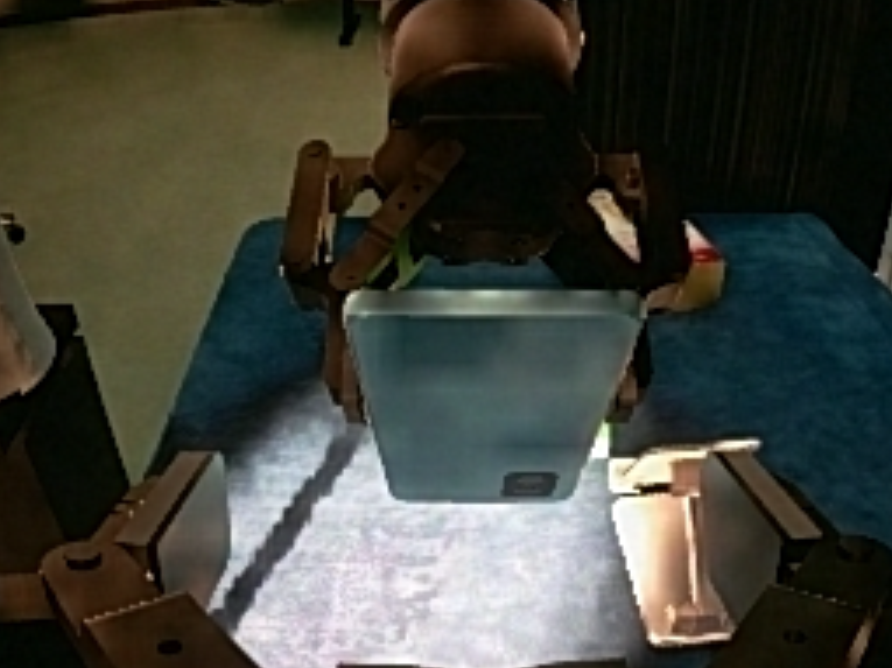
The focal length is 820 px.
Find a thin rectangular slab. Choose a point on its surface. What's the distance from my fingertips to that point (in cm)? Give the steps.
Where the fingertips would meet: at (463, 491), depth ≈ 14.6 cm
Thin rectangular slab: at (487, 435), depth ≈ 26.5 cm
Ahead = object depth - fingertip depth = 26.5 - 14.6 = 11.9 cm
Right of the fingertips ≈ 1.2 cm
Down from the fingertips ≈ 1.4 cm
Straight-line distance = √(ahead² + right² + down²) = √(11.9² + 1.2² + 1.4²) = 12.0 cm
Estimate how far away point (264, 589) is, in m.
0.439
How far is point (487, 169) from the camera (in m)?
0.292
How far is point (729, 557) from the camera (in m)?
0.122
